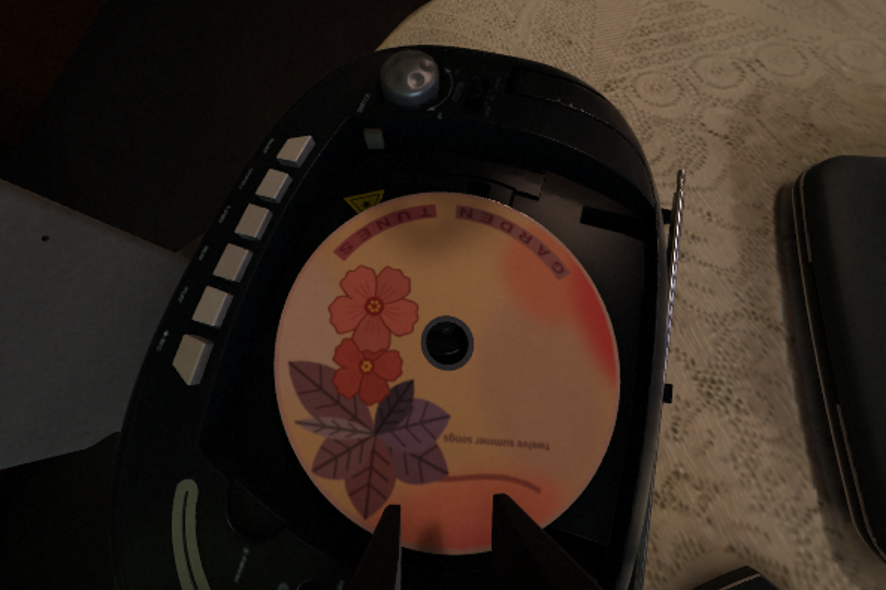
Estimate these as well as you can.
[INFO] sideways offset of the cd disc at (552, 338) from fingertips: Right: 4 centimeters
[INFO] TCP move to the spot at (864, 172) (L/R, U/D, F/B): Right: 31 centimeters / up: 10 centimeters / forward: 17 centimeters
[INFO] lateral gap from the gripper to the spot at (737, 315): Right: 23 centimeters
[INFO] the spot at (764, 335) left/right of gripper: Right
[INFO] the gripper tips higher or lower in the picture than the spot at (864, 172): Lower
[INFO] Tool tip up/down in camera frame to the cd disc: Up
